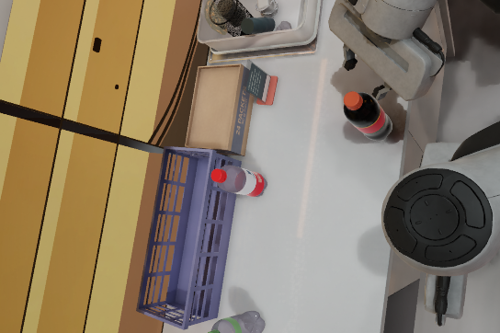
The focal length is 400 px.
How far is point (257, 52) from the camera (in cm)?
111.4
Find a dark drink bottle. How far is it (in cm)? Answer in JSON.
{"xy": [375, 126], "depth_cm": 79.4}
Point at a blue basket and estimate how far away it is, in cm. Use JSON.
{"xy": [200, 199], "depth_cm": 114.1}
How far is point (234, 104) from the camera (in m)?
1.02
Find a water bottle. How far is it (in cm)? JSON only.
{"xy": [245, 323], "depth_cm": 90.7}
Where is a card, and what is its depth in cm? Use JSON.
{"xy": [266, 87], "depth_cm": 105.9}
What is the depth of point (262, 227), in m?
1.03
